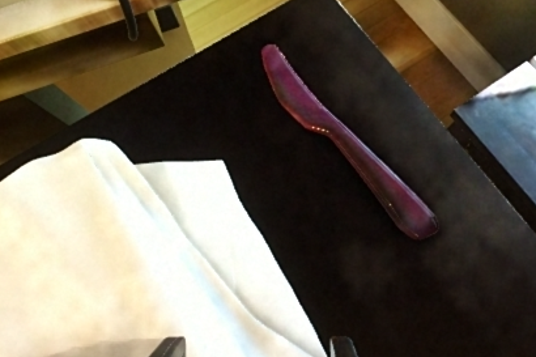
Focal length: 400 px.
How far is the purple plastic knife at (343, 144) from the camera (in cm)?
28.1
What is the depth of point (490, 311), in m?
0.247
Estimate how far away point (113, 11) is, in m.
0.338
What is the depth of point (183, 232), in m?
0.251
